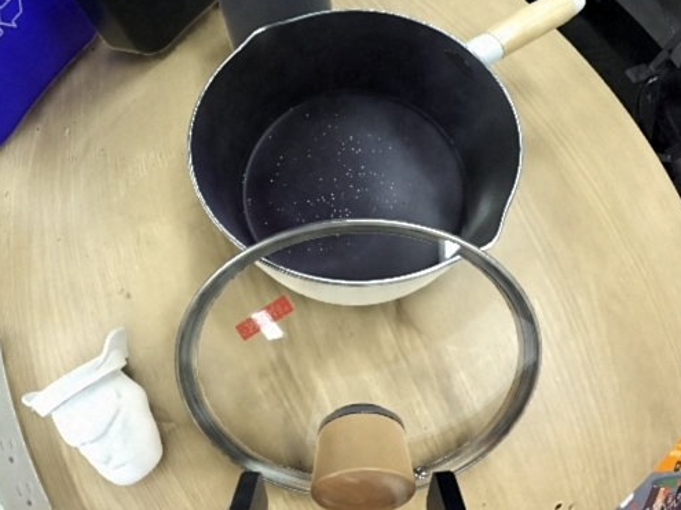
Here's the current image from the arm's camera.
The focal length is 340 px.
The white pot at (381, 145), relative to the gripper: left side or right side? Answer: right
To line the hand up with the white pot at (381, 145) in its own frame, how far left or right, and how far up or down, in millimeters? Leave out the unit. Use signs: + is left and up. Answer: -24, 127
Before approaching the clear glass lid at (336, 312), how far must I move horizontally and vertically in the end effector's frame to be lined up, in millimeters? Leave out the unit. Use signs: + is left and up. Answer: 4, 58
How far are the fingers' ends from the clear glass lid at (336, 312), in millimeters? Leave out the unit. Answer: 62
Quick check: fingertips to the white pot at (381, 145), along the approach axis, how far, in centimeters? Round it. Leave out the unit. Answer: 15
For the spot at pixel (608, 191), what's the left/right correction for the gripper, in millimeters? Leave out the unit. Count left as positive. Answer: -220
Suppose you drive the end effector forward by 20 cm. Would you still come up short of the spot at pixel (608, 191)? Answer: No.
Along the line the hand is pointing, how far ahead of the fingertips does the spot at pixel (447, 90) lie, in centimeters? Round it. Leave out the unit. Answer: 13
